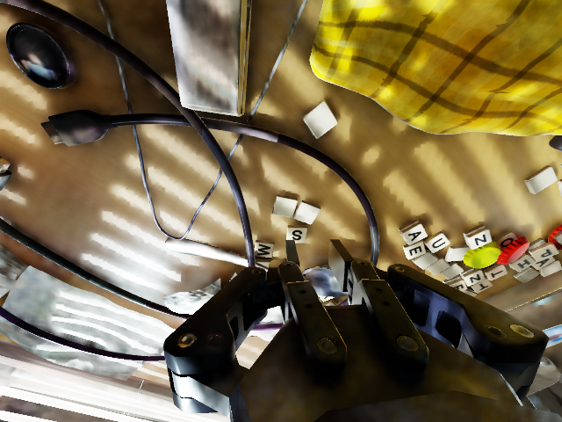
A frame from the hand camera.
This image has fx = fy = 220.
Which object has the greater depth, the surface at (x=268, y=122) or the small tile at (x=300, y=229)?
the small tile at (x=300, y=229)
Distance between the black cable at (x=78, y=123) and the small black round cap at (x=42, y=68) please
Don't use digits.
thirty-six millimetres
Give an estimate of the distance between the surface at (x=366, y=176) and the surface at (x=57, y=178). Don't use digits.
two hundred forty-nine millimetres
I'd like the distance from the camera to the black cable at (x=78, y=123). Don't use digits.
one hundred forty millimetres
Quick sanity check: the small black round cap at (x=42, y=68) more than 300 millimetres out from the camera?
nope
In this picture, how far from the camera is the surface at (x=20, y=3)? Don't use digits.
one hundred twelve millimetres
